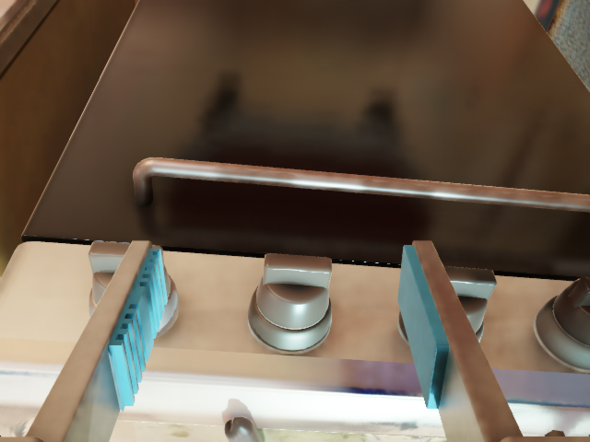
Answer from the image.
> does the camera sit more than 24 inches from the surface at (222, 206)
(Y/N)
N
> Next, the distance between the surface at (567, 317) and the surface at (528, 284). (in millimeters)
58 millimeters
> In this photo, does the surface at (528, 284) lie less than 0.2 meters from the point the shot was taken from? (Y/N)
N
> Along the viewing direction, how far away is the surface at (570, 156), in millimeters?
527 millimeters
